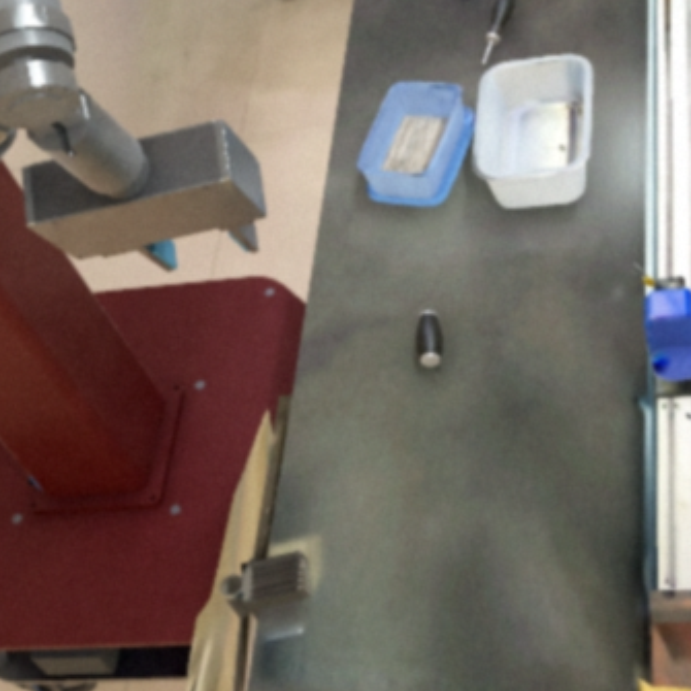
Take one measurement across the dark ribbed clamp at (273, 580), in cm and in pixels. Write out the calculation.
Actual size ≈ 6.5 cm
Opposite edges: (226, 601), (307, 567)
Size in the image = √((307 - 226)² + (601 - 567)²) = 88 px
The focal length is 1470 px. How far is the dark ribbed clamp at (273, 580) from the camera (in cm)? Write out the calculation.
Depth = focal length · actual size / size in the image = 1470 · 6.5 / 88 = 108.6 cm
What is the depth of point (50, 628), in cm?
167.3
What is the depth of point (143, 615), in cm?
165.0
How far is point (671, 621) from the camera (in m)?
0.991
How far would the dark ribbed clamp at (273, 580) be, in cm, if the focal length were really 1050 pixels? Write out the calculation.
Depth = focal length · actual size / size in the image = 1050 · 6.5 / 88 = 77.6 cm
